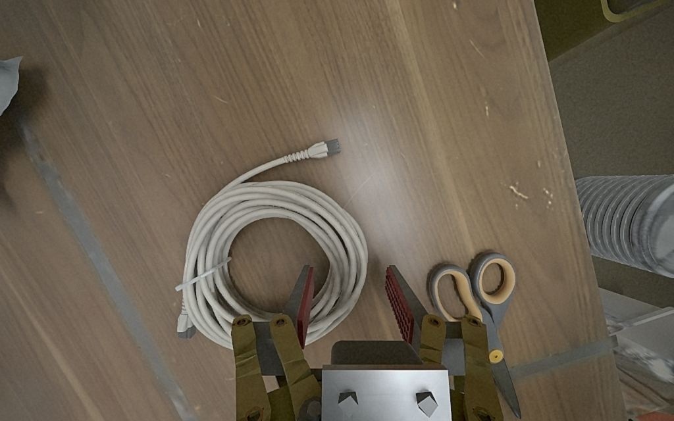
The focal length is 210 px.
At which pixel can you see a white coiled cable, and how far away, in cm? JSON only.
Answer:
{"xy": [199, 302], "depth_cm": 17.4}

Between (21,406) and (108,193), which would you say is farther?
(21,406)

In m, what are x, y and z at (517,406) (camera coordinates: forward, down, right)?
(0.224, 0.212, 0.195)

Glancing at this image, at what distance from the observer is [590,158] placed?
40.99 inches

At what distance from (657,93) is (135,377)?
207.1 centimetres

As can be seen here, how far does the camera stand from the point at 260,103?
189mm

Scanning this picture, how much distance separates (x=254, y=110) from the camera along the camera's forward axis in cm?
19.0

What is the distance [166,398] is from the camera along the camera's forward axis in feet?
0.757

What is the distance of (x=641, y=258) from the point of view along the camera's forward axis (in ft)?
1.764

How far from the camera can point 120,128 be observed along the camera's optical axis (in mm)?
192

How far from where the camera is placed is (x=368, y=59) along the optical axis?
18.4cm

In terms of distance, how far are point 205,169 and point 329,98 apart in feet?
0.440

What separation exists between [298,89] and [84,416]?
16.85 inches

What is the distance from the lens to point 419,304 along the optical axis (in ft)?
0.406

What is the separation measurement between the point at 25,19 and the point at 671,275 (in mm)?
1233

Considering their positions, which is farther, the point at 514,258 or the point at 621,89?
the point at 621,89

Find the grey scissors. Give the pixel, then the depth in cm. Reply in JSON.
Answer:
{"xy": [488, 315], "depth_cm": 20.2}

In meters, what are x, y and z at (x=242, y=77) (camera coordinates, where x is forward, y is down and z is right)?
(0.186, -0.120, -0.085)

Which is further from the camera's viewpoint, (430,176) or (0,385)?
(0,385)
